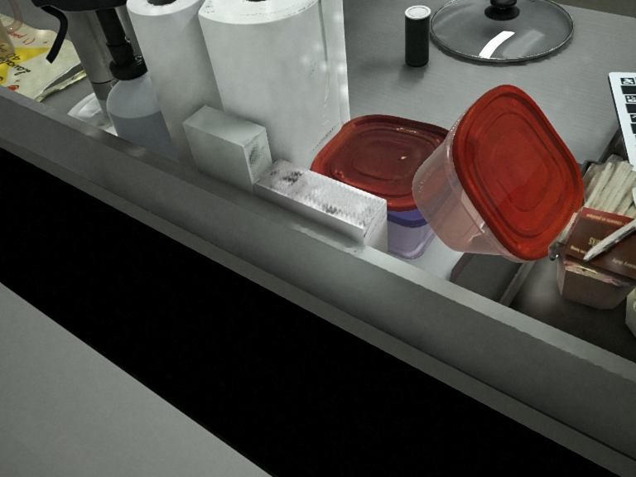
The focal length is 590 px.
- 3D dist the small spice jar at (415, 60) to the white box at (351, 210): 476 mm
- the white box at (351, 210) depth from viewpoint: 592 mm
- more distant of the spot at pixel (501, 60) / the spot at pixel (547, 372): The spot at pixel (501, 60)
